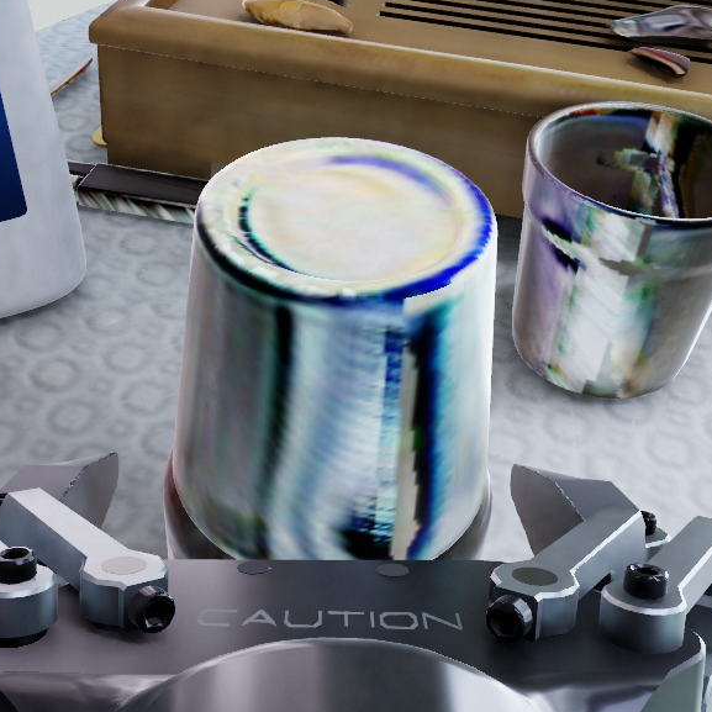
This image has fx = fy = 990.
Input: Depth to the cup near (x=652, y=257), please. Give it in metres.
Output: 0.277 metres
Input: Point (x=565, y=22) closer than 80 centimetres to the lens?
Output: yes
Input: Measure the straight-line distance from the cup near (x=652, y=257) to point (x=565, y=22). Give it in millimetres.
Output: 158 millimetres
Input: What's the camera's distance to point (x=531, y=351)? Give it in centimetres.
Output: 32.5 centimetres
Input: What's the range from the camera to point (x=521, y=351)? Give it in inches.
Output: 13.1 inches
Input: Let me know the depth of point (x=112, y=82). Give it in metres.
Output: 0.377 metres
